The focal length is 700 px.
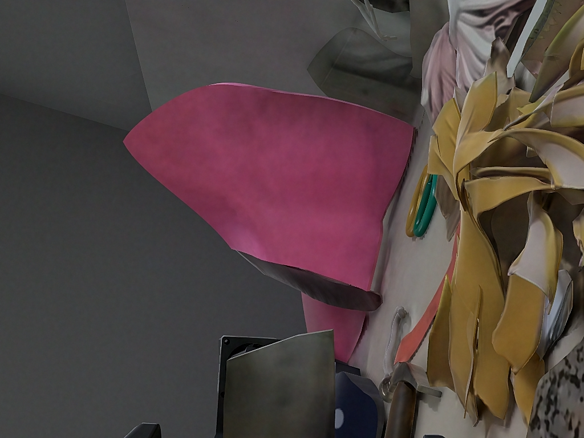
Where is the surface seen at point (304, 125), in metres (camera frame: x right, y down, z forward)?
(0.019, -0.136, 1.028)

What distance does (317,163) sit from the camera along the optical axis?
1.059 metres

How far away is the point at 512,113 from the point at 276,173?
19.92 inches

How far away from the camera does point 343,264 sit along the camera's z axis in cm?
101.6

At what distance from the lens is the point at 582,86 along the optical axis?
363mm

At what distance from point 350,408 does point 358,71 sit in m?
0.634

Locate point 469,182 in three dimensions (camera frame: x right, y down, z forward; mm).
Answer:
(109, -23, 433)

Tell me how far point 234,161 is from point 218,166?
0.033 m

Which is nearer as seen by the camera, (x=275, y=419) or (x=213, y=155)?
(x=275, y=419)

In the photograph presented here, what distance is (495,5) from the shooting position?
694 millimetres

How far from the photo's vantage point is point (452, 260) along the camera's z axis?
0.668 m

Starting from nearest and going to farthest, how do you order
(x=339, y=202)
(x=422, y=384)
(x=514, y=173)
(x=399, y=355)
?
(x=514, y=173) < (x=422, y=384) < (x=399, y=355) < (x=339, y=202)

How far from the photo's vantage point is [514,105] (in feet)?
1.663

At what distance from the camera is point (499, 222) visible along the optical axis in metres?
0.455

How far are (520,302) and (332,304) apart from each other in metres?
0.655

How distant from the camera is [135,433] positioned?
0.098 metres

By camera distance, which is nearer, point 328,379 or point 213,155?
point 328,379
